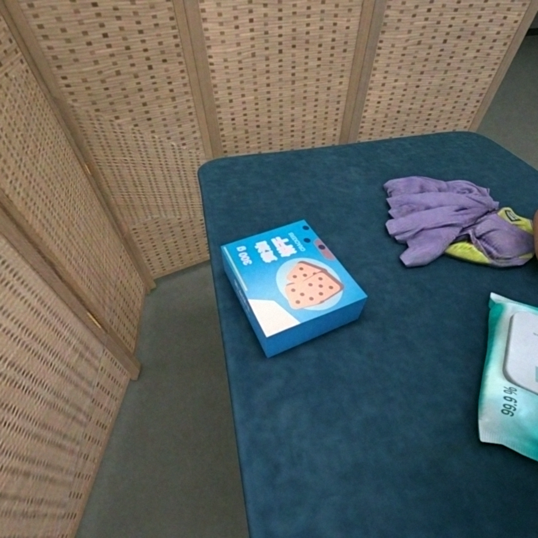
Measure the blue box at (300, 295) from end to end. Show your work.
True size ≈ 16.8 cm
Opposite edges: (272, 229), (318, 335)
Size in the image = √((318 − 272)² + (335 − 229)²) = 116 px
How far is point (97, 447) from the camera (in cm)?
87.7
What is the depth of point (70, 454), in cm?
76.1
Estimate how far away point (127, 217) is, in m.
1.080
